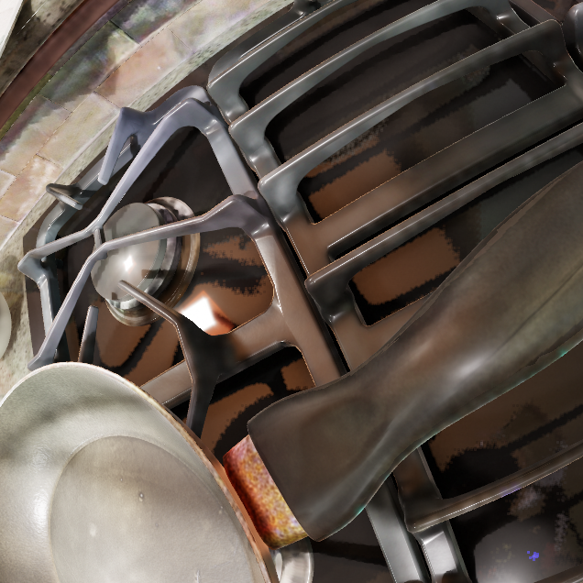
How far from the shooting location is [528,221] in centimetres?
7.9

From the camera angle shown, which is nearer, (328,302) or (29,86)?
(328,302)

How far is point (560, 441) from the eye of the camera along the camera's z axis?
0.166 metres

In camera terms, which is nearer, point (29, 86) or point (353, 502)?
point (353, 502)

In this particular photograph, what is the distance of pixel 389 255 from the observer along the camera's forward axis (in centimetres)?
23.0

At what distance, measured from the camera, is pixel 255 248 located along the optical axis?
26.9 cm

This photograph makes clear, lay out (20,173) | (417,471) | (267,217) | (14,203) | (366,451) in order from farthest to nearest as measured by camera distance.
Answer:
(14,203) > (20,173) > (267,217) > (417,471) > (366,451)

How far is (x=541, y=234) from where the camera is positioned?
76 millimetres

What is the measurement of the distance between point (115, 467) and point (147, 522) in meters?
0.032

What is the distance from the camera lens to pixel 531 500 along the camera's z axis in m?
0.164

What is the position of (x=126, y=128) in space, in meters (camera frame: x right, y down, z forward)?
(-0.129, -0.135, 0.298)

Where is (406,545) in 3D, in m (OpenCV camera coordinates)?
(0.057, 0.116, 0.161)

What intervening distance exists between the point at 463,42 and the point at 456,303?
0.259 metres

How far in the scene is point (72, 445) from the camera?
184 mm

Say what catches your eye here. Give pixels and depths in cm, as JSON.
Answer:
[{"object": "grate", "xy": [254, 343], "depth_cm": 22.3}]

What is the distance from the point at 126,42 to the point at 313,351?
1.105ft

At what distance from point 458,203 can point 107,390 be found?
0.171 metres

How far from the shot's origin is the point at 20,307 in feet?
1.300
